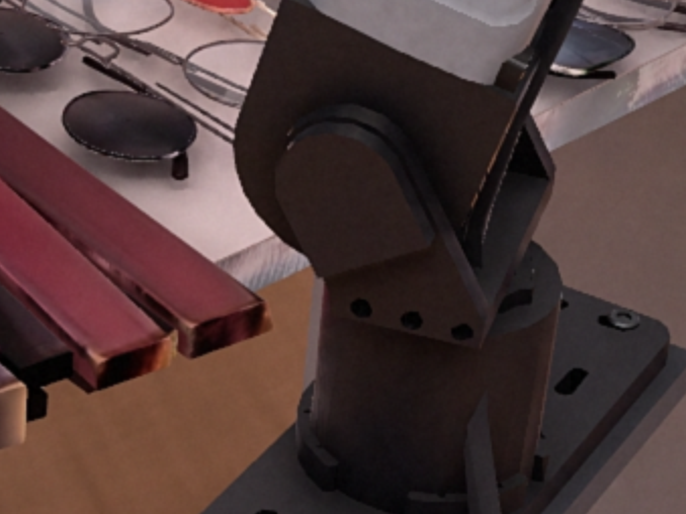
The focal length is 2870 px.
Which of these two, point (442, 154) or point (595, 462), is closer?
point (442, 154)

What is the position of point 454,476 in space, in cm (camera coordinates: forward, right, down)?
(75.5, 2.9, 5.8)

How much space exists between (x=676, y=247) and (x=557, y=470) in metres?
0.877

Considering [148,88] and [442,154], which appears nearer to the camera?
[442,154]

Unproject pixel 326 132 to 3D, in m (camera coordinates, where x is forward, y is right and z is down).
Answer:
(0.692, -0.004, -0.030)

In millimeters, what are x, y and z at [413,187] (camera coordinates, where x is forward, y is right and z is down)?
(699, 17, -17)

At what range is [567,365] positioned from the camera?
0.830 meters

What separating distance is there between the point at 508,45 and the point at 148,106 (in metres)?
0.299

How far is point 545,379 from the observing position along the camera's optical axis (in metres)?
0.762

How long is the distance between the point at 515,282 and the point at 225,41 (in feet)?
0.947

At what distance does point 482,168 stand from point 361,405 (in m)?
0.084

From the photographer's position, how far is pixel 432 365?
2.414 ft

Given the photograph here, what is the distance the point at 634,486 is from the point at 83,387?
939mm

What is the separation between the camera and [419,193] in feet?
2.294

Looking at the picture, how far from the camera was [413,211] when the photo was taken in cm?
69.6

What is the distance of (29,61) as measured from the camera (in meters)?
0.983

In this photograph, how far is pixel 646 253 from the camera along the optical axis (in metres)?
1.671

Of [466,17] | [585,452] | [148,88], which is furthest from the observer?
[148,88]

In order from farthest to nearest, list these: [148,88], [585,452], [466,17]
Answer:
[148,88], [585,452], [466,17]

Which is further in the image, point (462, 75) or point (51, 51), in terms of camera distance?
point (51, 51)

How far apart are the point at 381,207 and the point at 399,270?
2.2 cm

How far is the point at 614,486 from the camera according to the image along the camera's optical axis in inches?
69.07

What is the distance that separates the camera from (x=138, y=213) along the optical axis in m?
0.906
